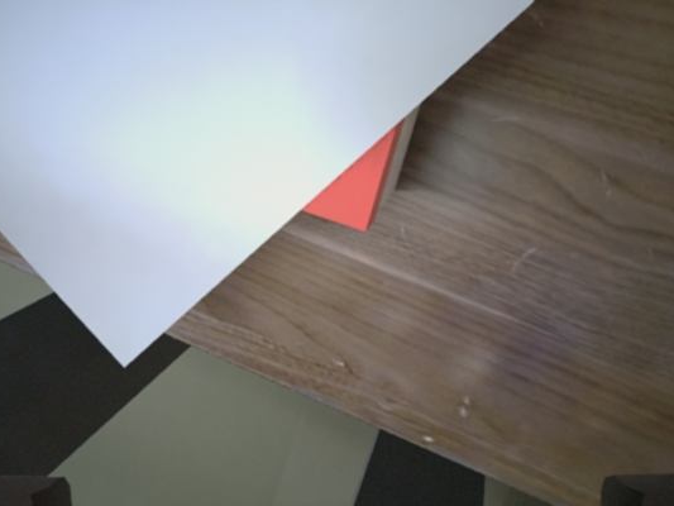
direct distance the red lid at column 340, row 200–the surface at column 435, row 435: 19.6 cm
camera range to the surface at column 47, row 449: 69.8 cm
the surface at column 435, row 435 vs the surface at column 128, row 105 farther: the surface at column 435, row 435
the red lid at column 340, row 200 camera depth: 27.3 cm
